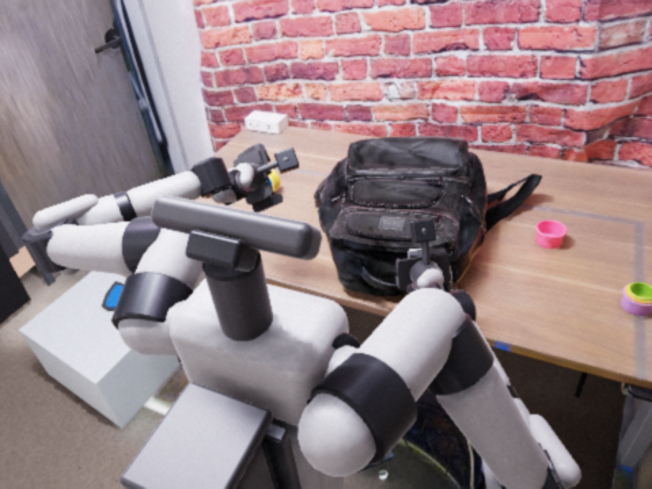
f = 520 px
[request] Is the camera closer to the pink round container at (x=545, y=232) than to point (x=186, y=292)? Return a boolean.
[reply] False
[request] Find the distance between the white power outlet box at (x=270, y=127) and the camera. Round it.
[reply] About 6 feet
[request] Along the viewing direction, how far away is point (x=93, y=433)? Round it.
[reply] About 6 feet
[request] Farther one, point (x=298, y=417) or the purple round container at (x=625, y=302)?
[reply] The purple round container at (x=625, y=302)
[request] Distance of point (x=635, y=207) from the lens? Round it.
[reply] About 4 feet
